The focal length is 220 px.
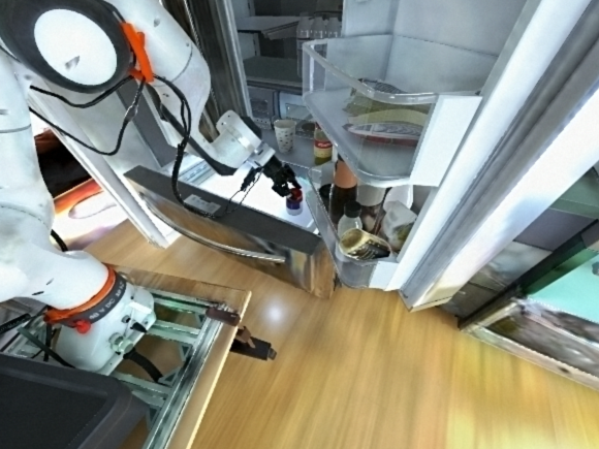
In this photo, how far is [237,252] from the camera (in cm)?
71.4

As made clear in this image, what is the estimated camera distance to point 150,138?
4.243ft

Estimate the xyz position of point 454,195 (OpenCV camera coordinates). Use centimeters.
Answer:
(20.1, -3.7, 28.8)

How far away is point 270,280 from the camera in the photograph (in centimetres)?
150.6

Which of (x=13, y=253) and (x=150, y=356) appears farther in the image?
(x=150, y=356)

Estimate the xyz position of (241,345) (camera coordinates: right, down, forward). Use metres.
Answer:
(-0.286, 0.593, 1.076)

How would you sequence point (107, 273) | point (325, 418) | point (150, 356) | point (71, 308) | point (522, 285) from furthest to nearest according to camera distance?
point (325, 418) > point (522, 285) > point (150, 356) > point (107, 273) > point (71, 308)

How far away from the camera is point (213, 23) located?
0.617m

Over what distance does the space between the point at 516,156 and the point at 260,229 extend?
23.36 inches

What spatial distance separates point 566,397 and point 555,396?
0.159 feet

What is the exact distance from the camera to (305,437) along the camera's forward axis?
97.4 centimetres

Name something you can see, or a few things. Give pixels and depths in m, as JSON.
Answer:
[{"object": "container", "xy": [368, 246], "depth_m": 0.387}]

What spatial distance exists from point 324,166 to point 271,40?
1041 mm

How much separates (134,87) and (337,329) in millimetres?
1629

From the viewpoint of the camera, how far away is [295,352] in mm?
1202

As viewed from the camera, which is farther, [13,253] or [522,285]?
[522,285]

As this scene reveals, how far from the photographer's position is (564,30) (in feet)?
0.554

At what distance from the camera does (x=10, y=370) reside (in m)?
0.396
